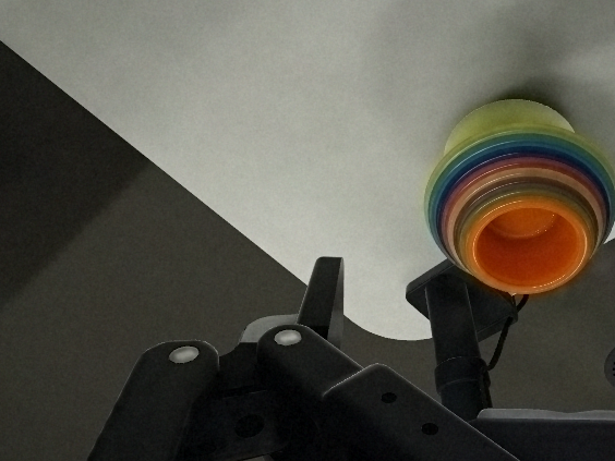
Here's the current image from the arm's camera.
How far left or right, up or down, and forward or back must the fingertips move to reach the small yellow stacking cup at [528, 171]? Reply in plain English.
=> 2.5 cm to the right, 1.1 cm up and 6.3 cm forward in the hand's frame.
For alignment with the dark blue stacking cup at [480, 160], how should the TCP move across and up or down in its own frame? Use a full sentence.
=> It's 0.7 cm to the right and 1.3 cm up in the gripper's frame.
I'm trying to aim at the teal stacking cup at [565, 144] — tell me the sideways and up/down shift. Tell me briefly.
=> Shift it 4.1 cm to the right and 2.0 cm up.
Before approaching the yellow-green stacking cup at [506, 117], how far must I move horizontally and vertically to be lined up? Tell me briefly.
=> 2.3 cm to the right and 2.5 cm up.
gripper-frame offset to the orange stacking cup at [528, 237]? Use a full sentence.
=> Move 3.4 cm to the right, 3.0 cm down and 9.3 cm forward.
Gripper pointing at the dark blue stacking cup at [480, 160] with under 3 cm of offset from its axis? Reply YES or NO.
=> YES.
